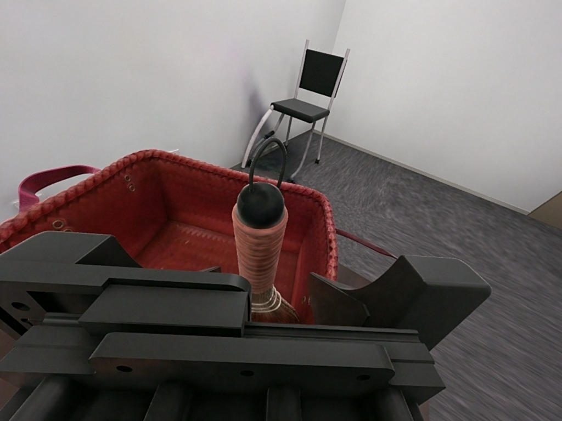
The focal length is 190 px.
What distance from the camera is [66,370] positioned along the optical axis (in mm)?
32

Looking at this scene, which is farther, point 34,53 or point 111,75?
point 111,75

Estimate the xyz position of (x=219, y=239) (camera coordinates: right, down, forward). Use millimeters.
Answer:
(-144, 68, 443)

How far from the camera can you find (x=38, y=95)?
73.8cm

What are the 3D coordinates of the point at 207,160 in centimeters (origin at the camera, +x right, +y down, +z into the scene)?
(-63.1, -42.8, 162.4)

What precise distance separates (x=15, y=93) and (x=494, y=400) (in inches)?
94.99

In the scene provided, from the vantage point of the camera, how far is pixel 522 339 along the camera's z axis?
45.04 inches

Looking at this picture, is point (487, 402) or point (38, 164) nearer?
point (38, 164)

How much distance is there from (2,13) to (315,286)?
48.90 inches

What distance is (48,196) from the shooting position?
90.0cm

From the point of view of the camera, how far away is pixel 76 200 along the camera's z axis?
0.857ft

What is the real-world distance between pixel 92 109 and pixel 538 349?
273.9 cm

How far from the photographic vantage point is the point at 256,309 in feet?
0.583

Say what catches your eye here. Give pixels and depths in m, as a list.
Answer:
- broom [259,254]: 0.097 m
- chair [287,108]: 1.725 m

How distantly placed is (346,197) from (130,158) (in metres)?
1.863

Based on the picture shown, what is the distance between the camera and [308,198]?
0.355m

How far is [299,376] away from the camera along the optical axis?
1.28 inches

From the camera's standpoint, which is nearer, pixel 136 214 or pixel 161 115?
pixel 136 214
